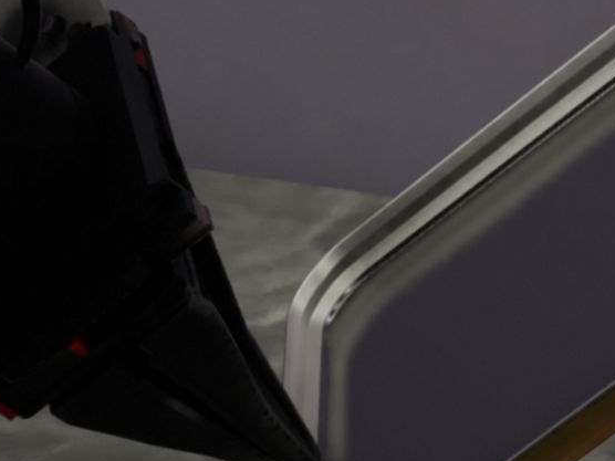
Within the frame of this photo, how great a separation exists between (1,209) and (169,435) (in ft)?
0.268

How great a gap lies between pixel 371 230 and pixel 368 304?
25 millimetres

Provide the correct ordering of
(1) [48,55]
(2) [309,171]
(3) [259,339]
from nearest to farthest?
(1) [48,55] → (3) [259,339] → (2) [309,171]

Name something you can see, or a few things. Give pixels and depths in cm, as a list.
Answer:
- square tin lid [502,299]: 103.0 cm

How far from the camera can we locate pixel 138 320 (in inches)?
38.52

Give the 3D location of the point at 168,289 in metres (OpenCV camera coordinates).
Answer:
(-0.036, 0.015, 0.974)

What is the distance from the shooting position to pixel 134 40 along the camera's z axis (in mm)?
1027

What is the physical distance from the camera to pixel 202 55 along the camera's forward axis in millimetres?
1490

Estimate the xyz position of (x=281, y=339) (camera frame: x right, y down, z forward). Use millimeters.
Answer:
(-9, 40, 1370)

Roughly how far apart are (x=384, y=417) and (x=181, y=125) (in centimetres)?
48.7

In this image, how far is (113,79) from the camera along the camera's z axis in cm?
100.4

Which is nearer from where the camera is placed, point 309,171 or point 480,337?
point 480,337

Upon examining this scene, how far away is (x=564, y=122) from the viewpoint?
1.085 metres

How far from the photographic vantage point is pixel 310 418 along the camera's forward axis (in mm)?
1059

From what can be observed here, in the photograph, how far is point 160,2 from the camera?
1486 mm

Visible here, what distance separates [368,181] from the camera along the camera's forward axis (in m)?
1.492

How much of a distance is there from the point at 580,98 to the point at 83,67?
0.154 m

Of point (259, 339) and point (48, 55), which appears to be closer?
point (48, 55)
